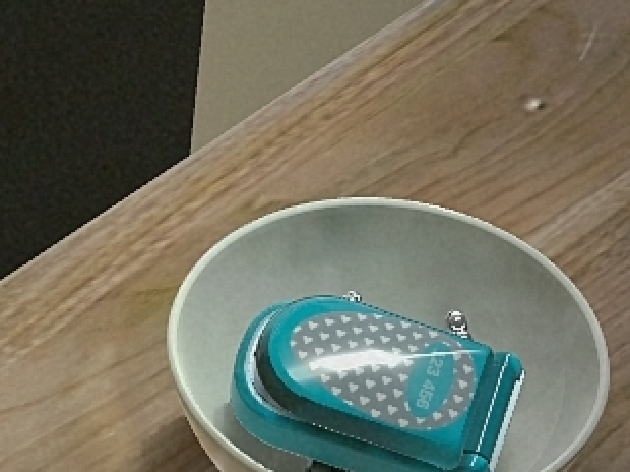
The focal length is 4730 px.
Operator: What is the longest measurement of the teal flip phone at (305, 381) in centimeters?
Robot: 9 centimeters
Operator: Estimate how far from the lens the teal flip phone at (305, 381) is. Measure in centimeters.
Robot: 149 centimeters
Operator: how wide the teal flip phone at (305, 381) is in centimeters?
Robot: 5 centimeters
